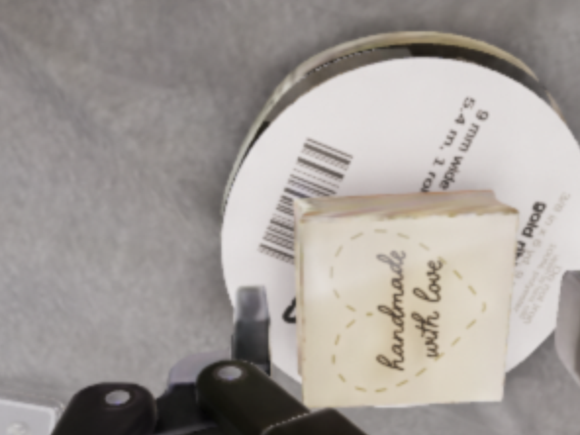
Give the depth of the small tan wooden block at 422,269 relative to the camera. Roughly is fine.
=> I'd say 17 centimeters.
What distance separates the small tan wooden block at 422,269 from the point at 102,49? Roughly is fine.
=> Estimated: 10 centimeters.
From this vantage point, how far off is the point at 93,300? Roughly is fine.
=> Around 21 centimeters.
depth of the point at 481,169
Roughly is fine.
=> About 18 centimeters from the camera.
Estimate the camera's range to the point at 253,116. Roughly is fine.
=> The depth is 20 centimeters.
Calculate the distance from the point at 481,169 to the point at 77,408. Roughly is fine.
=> About 12 centimeters apart.
